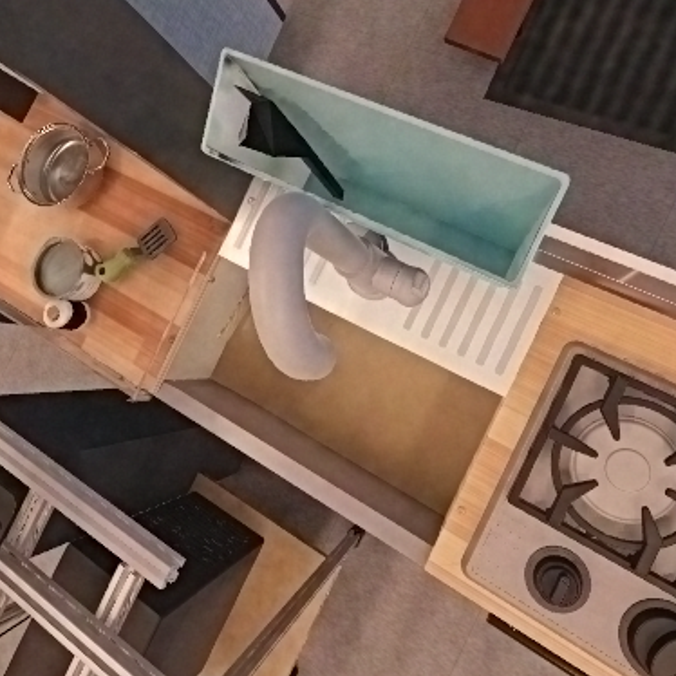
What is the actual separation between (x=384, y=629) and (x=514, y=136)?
0.986 m

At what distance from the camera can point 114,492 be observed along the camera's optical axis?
2.322ft

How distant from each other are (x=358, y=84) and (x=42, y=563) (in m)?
1.308

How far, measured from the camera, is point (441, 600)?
3.039 ft

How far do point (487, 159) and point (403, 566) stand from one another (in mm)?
874

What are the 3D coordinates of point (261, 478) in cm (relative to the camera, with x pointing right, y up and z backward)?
(-14.9, -27.9, -105.4)

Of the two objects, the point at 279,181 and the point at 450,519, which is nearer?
the point at 279,181

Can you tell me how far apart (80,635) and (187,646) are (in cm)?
35.6

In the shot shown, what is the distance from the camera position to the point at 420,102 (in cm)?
98.0

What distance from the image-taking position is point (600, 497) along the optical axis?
369mm

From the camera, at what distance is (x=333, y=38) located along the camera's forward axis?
105.2 cm

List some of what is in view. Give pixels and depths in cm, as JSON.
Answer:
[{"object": "silver metal pan", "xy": [69, 183], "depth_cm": 57.5}, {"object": "knob", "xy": [664, 631], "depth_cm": 34.8}, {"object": "small pot", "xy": [65, 266], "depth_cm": 53.6}, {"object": "tap spout", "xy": [275, 299], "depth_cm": 22.5}]

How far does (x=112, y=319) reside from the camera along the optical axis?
54.5 cm

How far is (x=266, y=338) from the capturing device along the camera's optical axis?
0.235 metres

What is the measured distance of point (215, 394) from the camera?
22.20 inches

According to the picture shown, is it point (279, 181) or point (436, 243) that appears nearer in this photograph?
point (279, 181)

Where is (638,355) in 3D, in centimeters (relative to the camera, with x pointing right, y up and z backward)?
(24.8, -1.0, -37.9)
